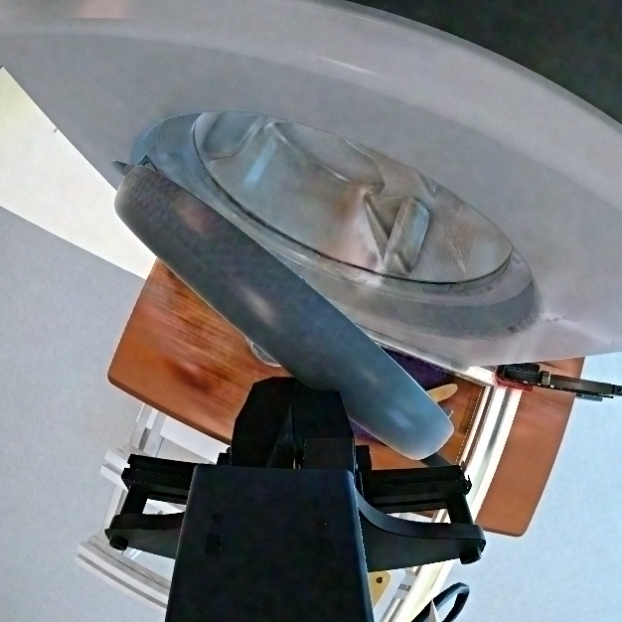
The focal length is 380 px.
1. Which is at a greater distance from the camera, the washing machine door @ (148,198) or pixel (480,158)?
washing machine door @ (148,198)
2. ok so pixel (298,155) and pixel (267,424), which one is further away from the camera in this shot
pixel (298,155)
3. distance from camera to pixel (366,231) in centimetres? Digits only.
37.0
